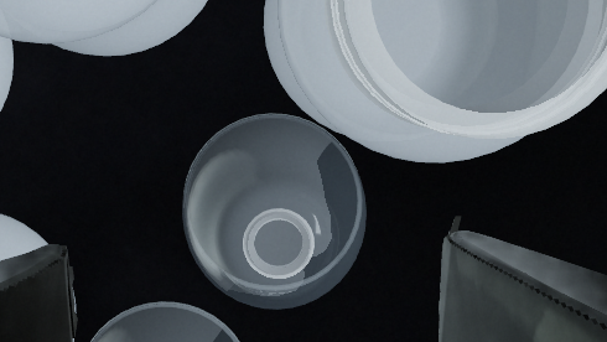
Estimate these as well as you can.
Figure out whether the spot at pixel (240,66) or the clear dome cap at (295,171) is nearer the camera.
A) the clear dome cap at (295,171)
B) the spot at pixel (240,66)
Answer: A)
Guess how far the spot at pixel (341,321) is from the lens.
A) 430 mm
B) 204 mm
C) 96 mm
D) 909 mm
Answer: B)
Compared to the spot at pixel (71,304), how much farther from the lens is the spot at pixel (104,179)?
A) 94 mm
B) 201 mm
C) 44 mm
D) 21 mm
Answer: A)
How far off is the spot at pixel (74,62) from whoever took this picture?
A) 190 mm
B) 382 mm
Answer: A)
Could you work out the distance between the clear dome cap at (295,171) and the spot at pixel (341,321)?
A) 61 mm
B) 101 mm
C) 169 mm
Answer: A)
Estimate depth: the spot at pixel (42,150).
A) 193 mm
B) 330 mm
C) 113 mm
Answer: A)
